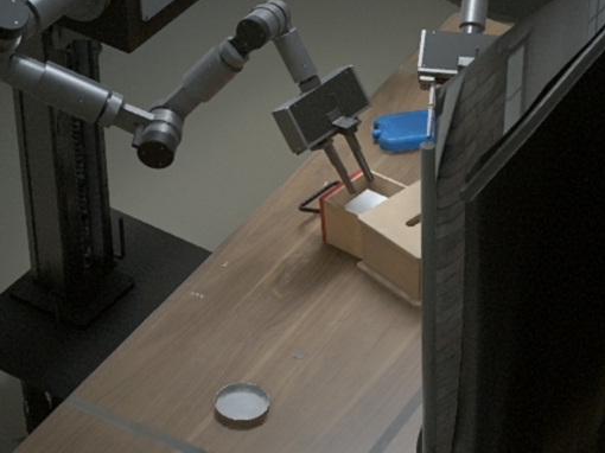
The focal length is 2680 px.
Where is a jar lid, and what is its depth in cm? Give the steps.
Position in the image: (243, 406)
Edges: (213, 404), (269, 404)
Span in the image = 269 - 213 = 56 px
Actual span ≈ 8.8 cm
Depth = focal length · actual span / span in the image = 2680 · 8.8 / 56 = 421.1 cm
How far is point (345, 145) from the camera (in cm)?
475.1
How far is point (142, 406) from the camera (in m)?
4.223
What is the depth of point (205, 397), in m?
4.239
